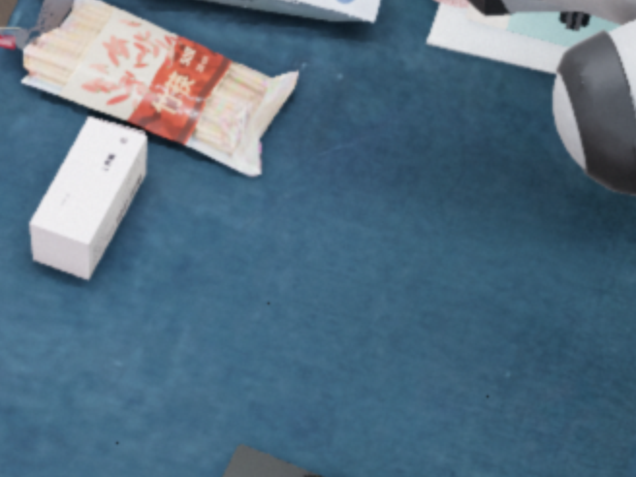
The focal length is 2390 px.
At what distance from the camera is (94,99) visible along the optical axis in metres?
2.25

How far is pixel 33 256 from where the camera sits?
216.2 centimetres

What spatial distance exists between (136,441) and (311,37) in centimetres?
47.0

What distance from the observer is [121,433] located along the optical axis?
2078mm

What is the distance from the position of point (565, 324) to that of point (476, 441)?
0.484 feet

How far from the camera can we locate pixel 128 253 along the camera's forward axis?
2.18 metres

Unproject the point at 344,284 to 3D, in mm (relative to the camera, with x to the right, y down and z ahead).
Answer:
(24, 41, 2176)

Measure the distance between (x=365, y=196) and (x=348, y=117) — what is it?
91mm

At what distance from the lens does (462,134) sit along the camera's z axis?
227.3 cm

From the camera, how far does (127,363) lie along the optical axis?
83.32 inches

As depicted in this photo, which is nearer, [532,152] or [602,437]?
[602,437]

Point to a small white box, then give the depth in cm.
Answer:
(105, 158), 215.7 cm

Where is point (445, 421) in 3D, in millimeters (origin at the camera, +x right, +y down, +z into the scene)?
(111, 161, 2106)

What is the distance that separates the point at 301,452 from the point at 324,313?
0.471 ft

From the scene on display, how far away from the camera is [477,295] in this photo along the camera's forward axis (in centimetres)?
217.8

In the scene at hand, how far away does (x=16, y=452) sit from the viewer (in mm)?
2061
